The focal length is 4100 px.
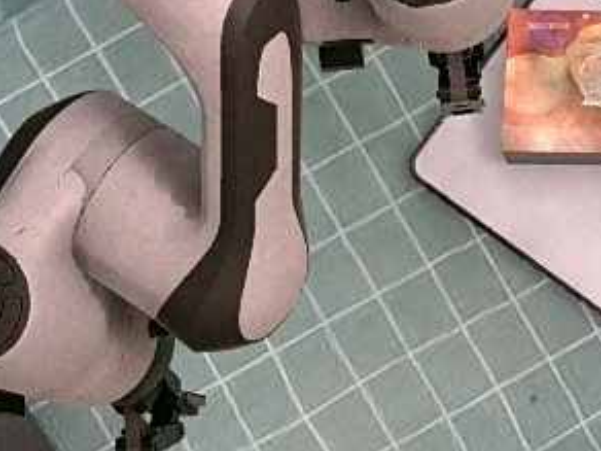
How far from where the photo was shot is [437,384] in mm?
2723

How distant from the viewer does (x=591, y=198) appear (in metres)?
2.726

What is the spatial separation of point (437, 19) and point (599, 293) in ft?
1.639

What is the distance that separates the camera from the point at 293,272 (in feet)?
7.580

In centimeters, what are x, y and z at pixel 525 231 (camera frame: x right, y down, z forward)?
(15.0, 0.4, 272.7)

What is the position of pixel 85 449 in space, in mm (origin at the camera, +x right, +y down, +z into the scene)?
(-143, 149, 2734)

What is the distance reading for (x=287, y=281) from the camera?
230.7 cm

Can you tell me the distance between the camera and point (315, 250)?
8.996ft

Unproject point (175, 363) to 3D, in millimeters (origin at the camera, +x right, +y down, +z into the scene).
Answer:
(-83, 92, 2738)

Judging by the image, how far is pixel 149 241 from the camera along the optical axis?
2296 mm

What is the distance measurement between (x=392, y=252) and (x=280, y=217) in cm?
46.0

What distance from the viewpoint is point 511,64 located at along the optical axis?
2.695 metres

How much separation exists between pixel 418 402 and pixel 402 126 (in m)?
0.186

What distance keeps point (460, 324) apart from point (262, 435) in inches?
5.92

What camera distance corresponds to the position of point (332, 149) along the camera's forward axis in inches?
108.31

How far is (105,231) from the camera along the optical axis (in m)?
2.309
